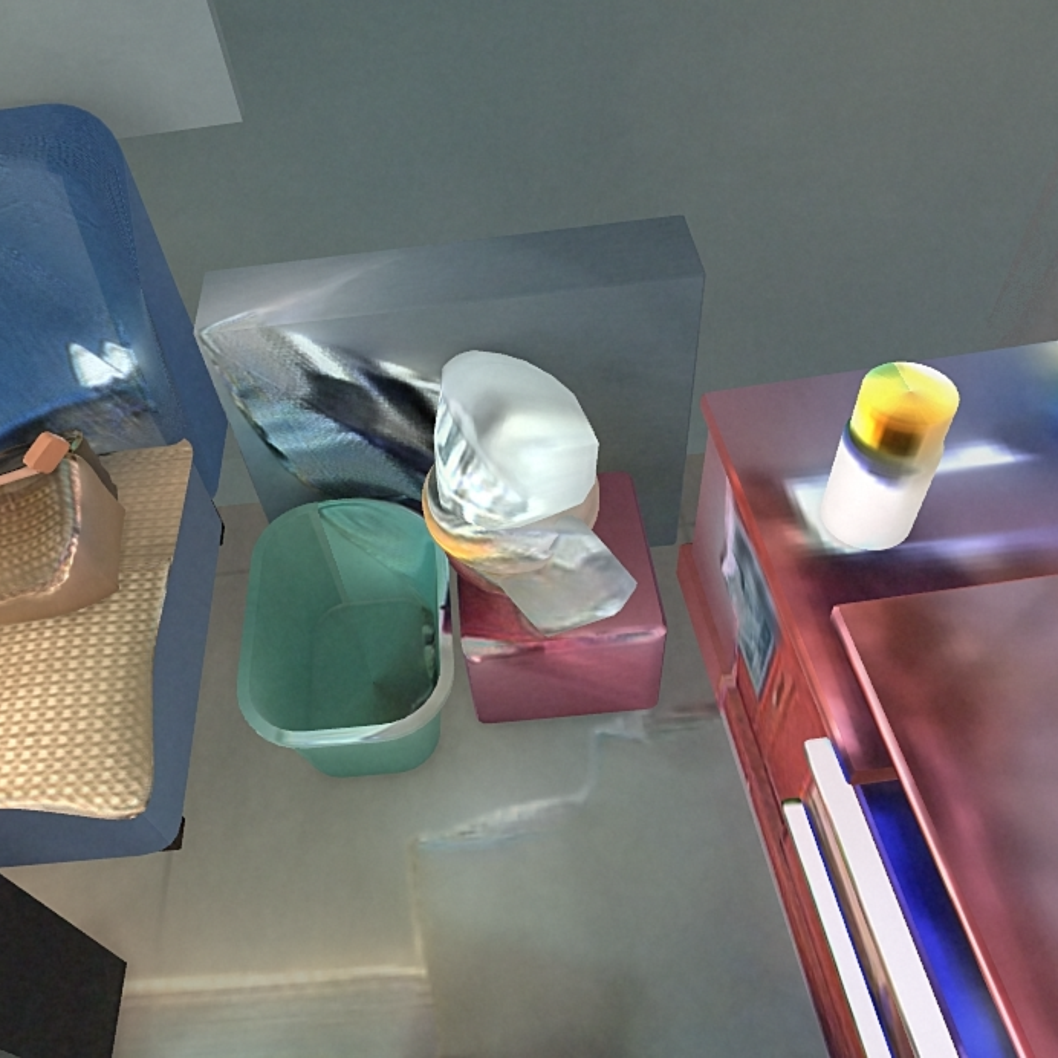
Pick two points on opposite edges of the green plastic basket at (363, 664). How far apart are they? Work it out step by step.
True size ≈ 39.0 cm
Endpoints: (345, 498), (345, 776)
Size in the image = 776 − 498 = 278 px
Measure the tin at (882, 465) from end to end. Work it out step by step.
True size ≈ 20.4 cm
Endpoints: (851, 545), (923, 365)
Size in the image = √((923 − 851)² + (545 − 365)²) = 194 px
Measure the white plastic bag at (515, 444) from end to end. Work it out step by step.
True size ≈ 20.9 cm
Endpoints: (505, 528), (526, 361)
Size in the image = √((526 − 505)² + (528 − 361)²) = 168 px
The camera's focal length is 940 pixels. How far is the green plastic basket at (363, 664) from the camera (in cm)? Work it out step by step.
Distance from the camera = focal length × true size / size in the image = 940 × 39.0 / 278 = 131.9 cm
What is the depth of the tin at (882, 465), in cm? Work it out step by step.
Distance from the camera = focal length × true size / size in the image = 940 × 20.4 / 194 = 98.8 cm
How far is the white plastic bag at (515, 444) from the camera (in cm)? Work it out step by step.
Distance from the camera = focal length × true size / size in the image = 940 × 20.9 / 168 = 116.9 cm
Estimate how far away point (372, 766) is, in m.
1.290
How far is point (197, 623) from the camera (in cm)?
123.7
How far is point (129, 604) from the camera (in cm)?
109.4
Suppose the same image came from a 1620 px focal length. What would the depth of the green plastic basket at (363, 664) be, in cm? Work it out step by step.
Distance from the camera = focal length × true size / size in the image = 1620 × 39.0 / 278 = 227.3 cm
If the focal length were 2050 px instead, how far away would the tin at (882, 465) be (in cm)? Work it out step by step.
Distance from the camera = focal length × true size / size in the image = 2050 × 20.4 / 194 = 215.6 cm
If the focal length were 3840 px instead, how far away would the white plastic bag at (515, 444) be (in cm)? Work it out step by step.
Distance from the camera = focal length × true size / size in the image = 3840 × 20.9 / 168 = 477.7 cm
